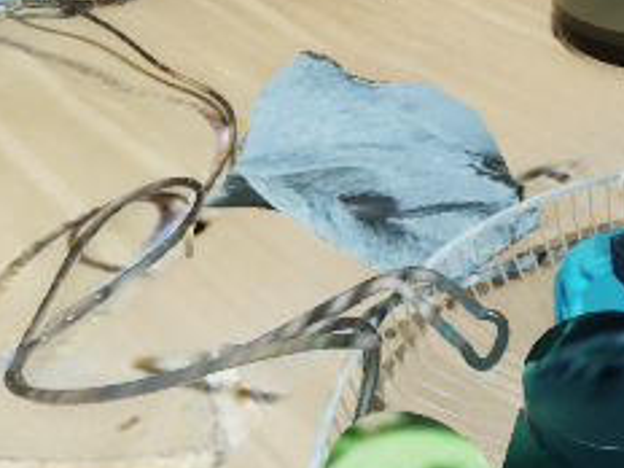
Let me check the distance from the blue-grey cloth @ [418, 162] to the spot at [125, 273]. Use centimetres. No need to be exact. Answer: Approx. 16 centimeters.
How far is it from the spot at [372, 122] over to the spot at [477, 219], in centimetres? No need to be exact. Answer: Approx. 12 centimeters.
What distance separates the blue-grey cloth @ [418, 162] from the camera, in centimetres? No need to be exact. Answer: Approx. 50 centimeters.
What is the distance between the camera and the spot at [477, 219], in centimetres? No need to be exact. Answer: Approx. 45 centimeters.
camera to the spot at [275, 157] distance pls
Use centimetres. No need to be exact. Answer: Approx. 54 centimeters.
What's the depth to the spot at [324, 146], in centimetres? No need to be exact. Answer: Approx. 54 centimeters.
